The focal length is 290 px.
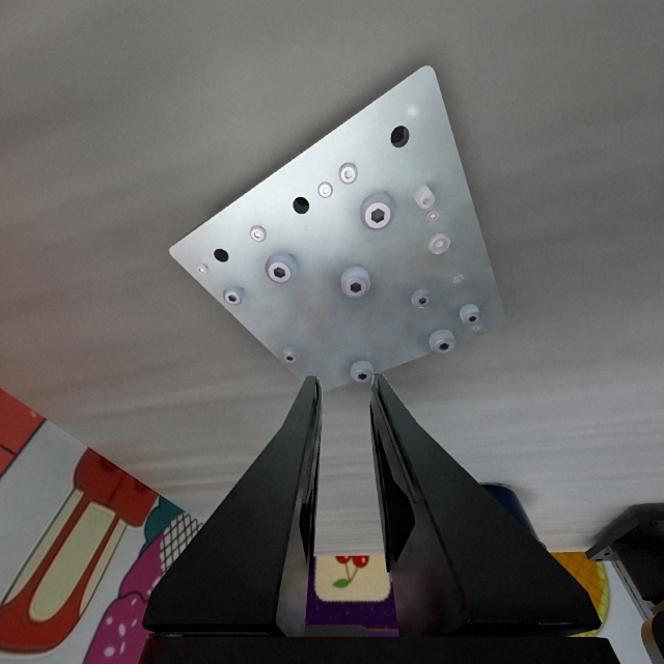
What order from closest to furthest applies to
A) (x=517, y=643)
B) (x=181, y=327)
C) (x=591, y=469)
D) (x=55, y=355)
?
1. (x=517, y=643)
2. (x=181, y=327)
3. (x=55, y=355)
4. (x=591, y=469)

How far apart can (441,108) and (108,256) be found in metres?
0.182

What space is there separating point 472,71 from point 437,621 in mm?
169

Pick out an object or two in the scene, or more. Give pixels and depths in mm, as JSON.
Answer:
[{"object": "silver screw", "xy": [354, 287], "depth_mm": 125}, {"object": "silver metal hardware", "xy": [280, 289], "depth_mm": 133}]

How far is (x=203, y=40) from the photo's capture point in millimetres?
108

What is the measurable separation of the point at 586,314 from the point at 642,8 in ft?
0.468

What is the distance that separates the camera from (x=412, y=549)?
2.81 inches

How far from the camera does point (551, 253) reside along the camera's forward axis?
15.9cm

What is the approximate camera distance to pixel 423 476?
6.8cm

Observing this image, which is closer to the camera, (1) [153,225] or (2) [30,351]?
(1) [153,225]

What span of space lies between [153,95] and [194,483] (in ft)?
1.322

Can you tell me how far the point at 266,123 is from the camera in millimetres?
125

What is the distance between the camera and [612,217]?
0.479ft

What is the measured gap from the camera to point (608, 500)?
1.238 feet

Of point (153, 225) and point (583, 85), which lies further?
point (153, 225)

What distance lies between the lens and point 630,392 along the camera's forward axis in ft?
0.770

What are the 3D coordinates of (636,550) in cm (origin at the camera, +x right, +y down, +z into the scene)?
(41.7, 29.9, 39.9)

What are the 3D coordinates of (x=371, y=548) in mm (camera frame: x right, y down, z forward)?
(76, 410, 553)
